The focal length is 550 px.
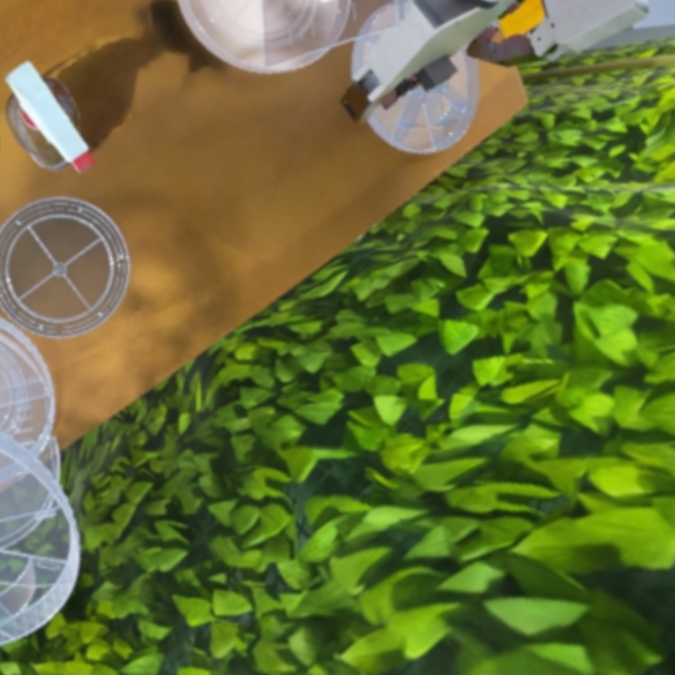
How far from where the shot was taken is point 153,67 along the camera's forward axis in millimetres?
553

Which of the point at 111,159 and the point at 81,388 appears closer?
the point at 111,159

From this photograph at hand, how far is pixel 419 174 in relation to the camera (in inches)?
31.33

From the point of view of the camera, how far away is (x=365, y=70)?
54.0 cm

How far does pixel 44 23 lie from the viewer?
1.544 feet

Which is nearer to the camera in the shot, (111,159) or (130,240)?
(111,159)

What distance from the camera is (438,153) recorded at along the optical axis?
805mm

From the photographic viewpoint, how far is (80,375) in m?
0.620

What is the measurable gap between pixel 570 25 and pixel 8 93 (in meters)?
0.662

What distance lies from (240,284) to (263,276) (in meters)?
0.033

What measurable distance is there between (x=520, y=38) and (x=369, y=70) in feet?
0.806

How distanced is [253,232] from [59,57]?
324mm

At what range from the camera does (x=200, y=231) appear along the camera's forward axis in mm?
646

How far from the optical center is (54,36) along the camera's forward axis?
1.580ft

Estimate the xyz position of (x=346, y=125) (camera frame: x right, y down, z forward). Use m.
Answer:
(0.017, -0.284, 0.708)

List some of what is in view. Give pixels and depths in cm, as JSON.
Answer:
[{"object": "clear round disc", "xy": [72, 281], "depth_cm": 57.9}, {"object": "clear plastic container", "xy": [265, 4], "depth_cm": 58.1}]

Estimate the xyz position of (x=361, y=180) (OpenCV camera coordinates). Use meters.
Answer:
(0.036, -0.216, 0.745)

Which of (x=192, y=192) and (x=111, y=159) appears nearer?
(x=111, y=159)
